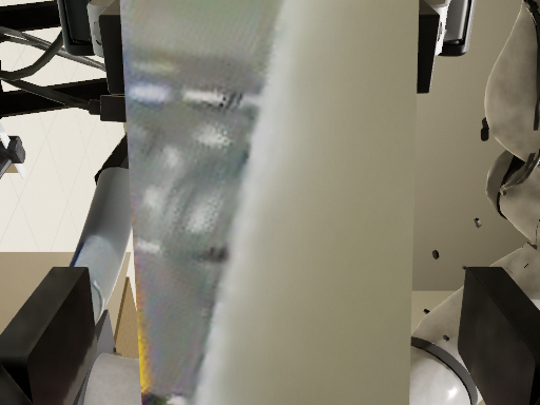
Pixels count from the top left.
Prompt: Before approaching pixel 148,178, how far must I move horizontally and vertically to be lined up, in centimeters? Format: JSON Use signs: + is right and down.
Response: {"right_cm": -3.4, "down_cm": -2.3}

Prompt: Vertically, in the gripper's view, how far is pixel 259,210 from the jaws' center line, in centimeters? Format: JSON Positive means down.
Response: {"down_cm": -1.5}

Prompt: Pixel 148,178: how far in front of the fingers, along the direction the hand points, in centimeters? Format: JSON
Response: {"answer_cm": 1.7}

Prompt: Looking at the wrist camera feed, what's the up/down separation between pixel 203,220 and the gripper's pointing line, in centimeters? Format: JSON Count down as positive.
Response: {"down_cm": -1.2}

